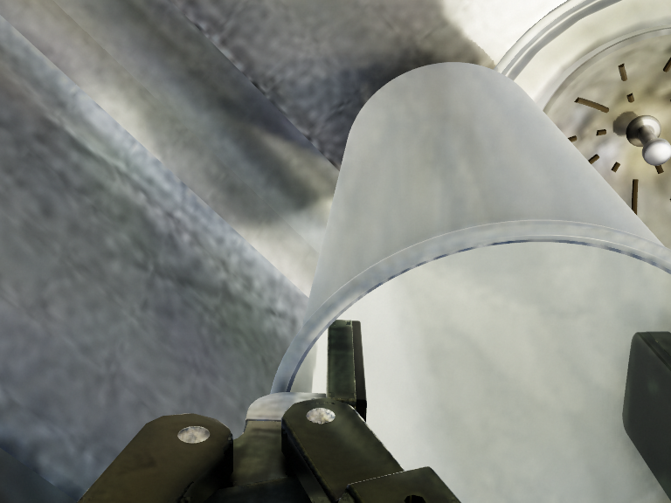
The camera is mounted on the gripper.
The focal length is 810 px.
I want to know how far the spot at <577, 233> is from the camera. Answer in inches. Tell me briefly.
4.8in from the camera.

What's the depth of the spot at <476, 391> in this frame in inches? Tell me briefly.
8.1in, roughly.

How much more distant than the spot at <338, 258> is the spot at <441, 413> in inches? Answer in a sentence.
It's 2.0in deeper.

